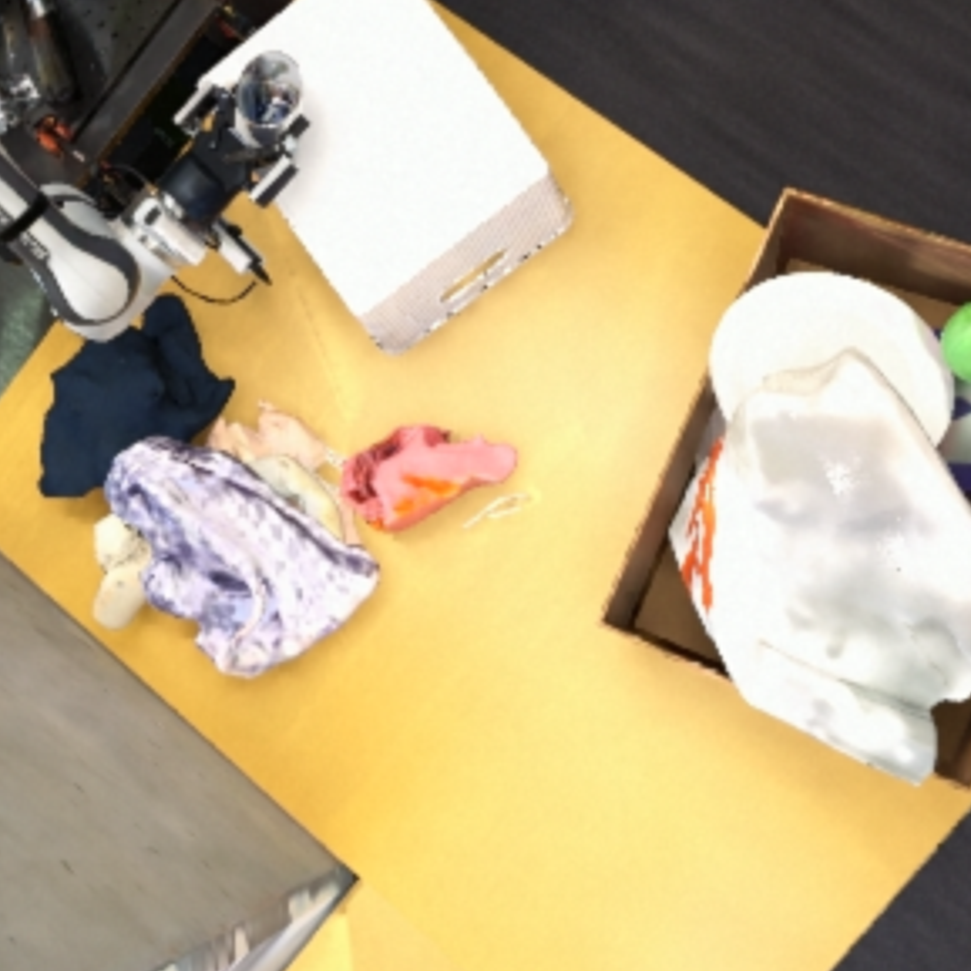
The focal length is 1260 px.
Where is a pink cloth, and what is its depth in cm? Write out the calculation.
Location: (408, 461)
Opposite edges: (348, 503), (483, 438)
Apparent size = √((483 - 348)² + (503 - 438)²) = 150 px
True size ≈ 18.3 cm
Depth = focal length · true size / apparent size = 1260 · 18.3 / 150 = 153.7 cm
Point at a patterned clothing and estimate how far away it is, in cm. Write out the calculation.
Location: (277, 576)
Opposite edges: (124, 450), (322, 637)
Apparent size = √((322 - 124)² + (637 - 450)²) = 272 px
True size ≈ 32.7 cm
Depth = focal length · true size / apparent size = 1260 · 32.7 / 272 = 151.5 cm
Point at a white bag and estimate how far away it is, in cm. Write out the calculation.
Location: (781, 579)
Opposite edges: (732, 414), (932, 704)
Apparent size = √((932 - 732)² + (704 - 414)²) = 352 px
True size ≈ 31.3 cm
Depth = focal length · true size / apparent size = 1260 · 31.3 / 352 = 112.0 cm
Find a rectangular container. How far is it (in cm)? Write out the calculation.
Location: (451, 193)
Opposite edges: (282, 13), (489, 288)
Apparent size = √((489 - 282)² + (288 - 13)²) = 344 px
True size ≈ 39.9 cm
Depth = focal length · true size / apparent size = 1260 · 39.9 / 344 = 146.1 cm
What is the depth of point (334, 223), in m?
1.44
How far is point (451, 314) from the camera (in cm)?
155.7
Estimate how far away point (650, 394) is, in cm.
150.0
